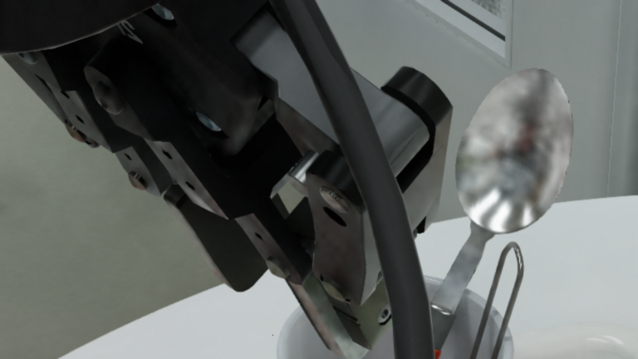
> Say which is more distant from the camera: the small steel ladle at (474, 355) or point (568, 11).
point (568, 11)
> Say which is more distant from the camera: the red handled spoon at (523, 135) or point (233, 80).
the red handled spoon at (523, 135)
> Say which is more distant from the camera: point (261, 216) or point (105, 271).
point (105, 271)
> Say which is more distant from the camera: point (131, 227) or point (198, 317).
point (131, 227)
> Quick one: depth of point (361, 353)? Round it. Spell it out.
thirty-seven centimetres
